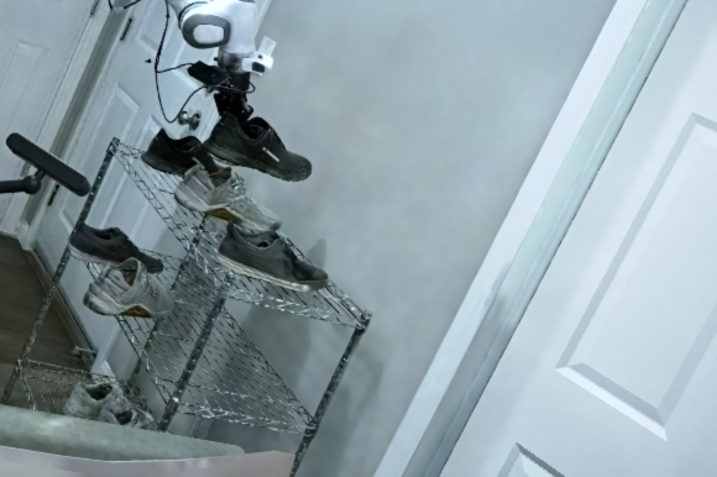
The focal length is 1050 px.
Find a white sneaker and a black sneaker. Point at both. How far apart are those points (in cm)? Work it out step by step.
White sneaker: at (118, 292), depth ≈ 254.2 cm
Black sneaker: at (281, 162), depth ≈ 258.6 cm
Gap across the image ≈ 50.5 cm
Depth gap = 258.6 - 254.2 = 4.4 cm
Straight-line distance = sqrt(gap across the image^2 + depth gap^2) = sqrt(50.5^2 + 4.4^2) = 50.7 cm
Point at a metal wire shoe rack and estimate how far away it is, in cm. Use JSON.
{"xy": [168, 413], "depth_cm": 227.3}
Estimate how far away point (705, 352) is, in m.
2.024
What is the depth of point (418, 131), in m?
2.568
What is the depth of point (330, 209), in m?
2.766
